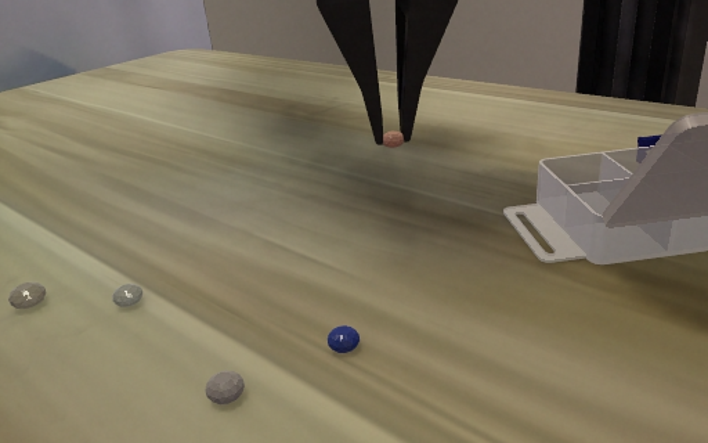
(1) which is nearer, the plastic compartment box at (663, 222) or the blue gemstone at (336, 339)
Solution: the blue gemstone
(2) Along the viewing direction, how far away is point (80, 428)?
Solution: approx. 18.5 centimeters
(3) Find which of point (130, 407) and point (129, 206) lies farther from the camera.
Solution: point (129, 206)
